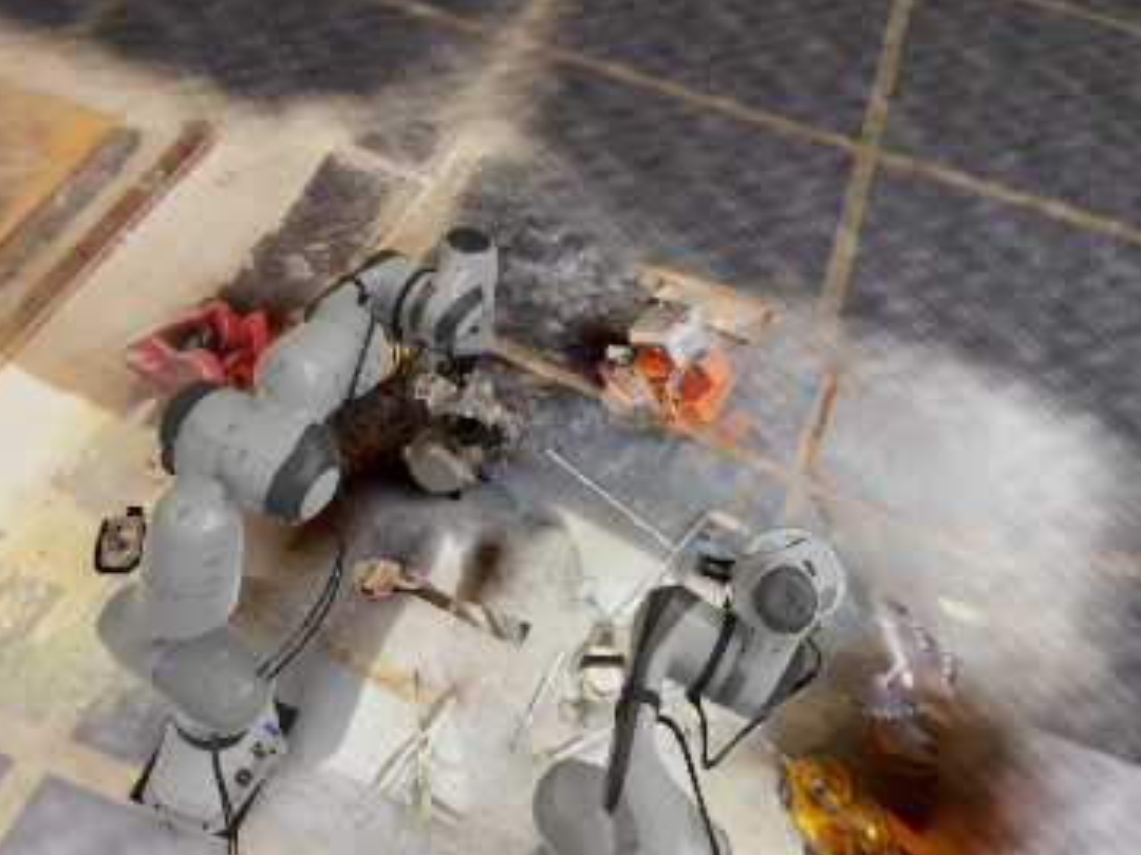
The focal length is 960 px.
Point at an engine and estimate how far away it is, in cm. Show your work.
Location: (451, 451)
Edges: (403, 457), (522, 434)
Size in pixels = sqrt((522 - 403)**2 + (457 - 434)**2) = 121 px
Real size ~ 21.9 cm
Depth = focal length * real size / size in pixels = 960 * 21.9 / 121 = 173.8 cm
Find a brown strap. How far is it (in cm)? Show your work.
Location: (508, 628)
Edges: (352, 571), (529, 626)
Size in pixels = sqrt((529 - 352)**2 + (626 - 571)**2) = 185 px
Real size ~ 32.5 cm
Depth = focal length * real size / size in pixels = 960 * 32.5 / 185 = 168.6 cm
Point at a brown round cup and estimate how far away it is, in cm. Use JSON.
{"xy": [606, 691], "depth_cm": 159.2}
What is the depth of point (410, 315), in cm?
138.0
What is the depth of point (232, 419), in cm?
107.5
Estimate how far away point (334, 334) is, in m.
1.141
